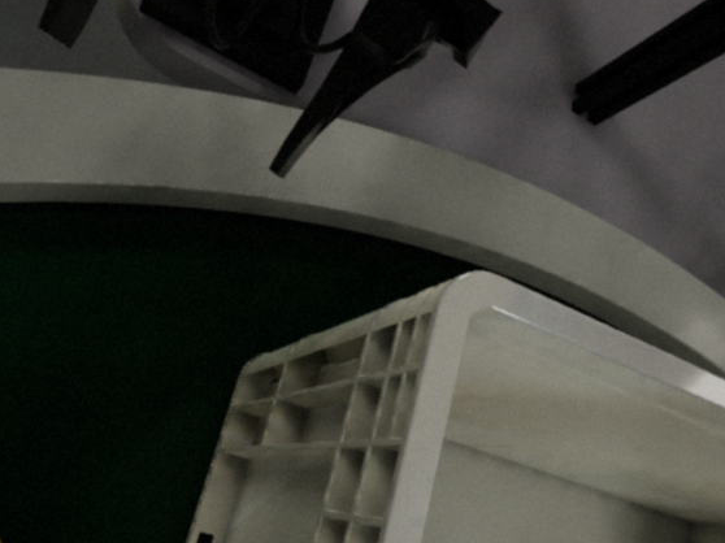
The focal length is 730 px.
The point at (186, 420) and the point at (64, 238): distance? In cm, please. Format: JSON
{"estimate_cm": 11.9}

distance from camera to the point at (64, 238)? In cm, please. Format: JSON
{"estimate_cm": 41.2}

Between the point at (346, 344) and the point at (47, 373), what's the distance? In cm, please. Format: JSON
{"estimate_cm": 16.5}

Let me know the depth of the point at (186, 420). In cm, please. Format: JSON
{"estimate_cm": 41.7}

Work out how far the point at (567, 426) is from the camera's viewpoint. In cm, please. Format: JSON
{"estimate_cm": 35.9}

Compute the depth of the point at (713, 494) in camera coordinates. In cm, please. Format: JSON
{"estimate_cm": 43.0}

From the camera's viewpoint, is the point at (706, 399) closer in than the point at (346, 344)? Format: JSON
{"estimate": true}

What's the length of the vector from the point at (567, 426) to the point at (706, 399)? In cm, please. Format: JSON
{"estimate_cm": 9.5}

